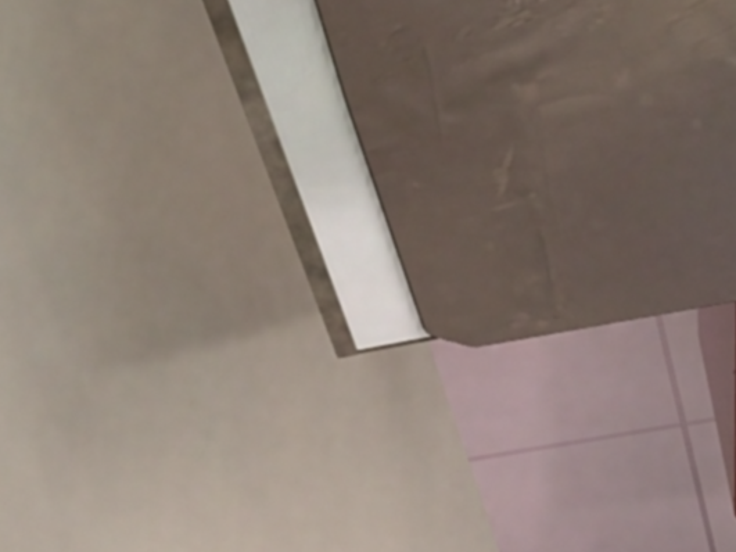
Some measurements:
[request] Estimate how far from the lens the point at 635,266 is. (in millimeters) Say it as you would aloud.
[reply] Three hundred sixty-two millimetres
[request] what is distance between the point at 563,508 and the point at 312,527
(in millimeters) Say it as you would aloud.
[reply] Six hundred fifty-four millimetres
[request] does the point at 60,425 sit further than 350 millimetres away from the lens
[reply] Yes
